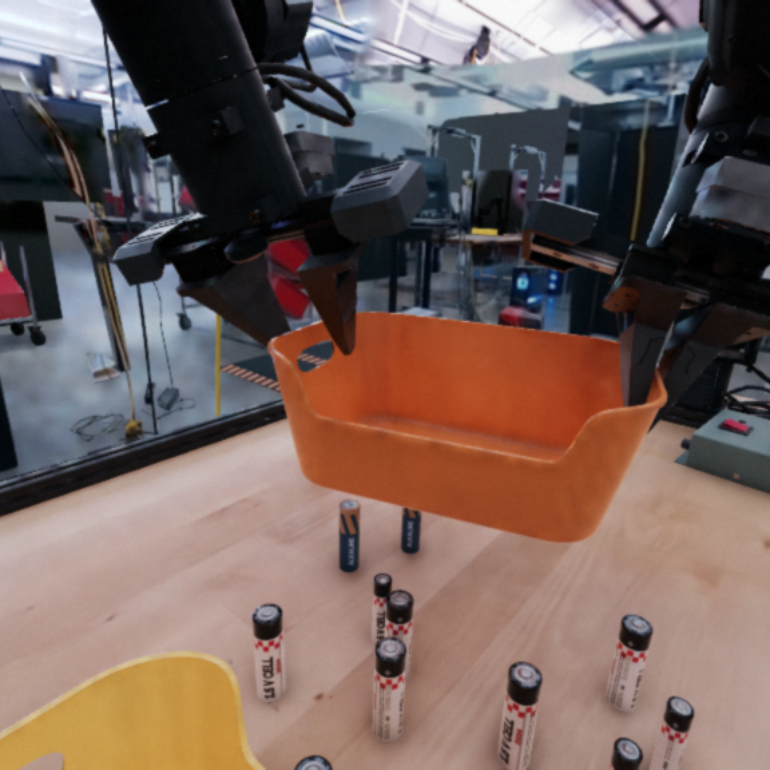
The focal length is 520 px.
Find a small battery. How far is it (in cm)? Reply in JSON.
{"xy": [669, 759], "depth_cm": 22.2}
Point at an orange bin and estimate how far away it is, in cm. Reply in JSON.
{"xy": [544, 472], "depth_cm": 23.9}
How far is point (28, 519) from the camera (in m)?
0.401
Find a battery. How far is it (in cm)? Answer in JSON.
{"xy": [264, 654], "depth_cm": 25.0}
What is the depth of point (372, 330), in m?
0.387
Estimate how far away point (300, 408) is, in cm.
27.5
